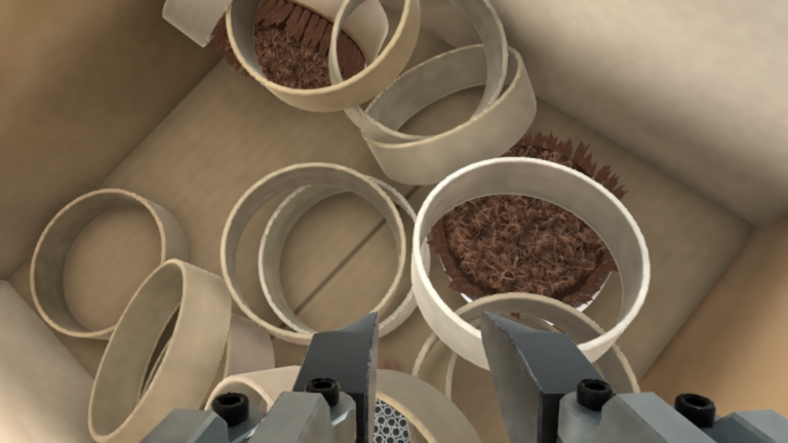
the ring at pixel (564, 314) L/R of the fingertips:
right
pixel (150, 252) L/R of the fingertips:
left
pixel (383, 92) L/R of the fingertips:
left
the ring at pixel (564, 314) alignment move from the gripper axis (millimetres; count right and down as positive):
(60, 23)
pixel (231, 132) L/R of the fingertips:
left
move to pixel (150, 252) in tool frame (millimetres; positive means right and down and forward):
(-163, 26, 195)
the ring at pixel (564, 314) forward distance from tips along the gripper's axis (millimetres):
73
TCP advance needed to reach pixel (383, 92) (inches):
7.1
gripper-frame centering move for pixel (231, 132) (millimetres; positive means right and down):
(-115, -48)
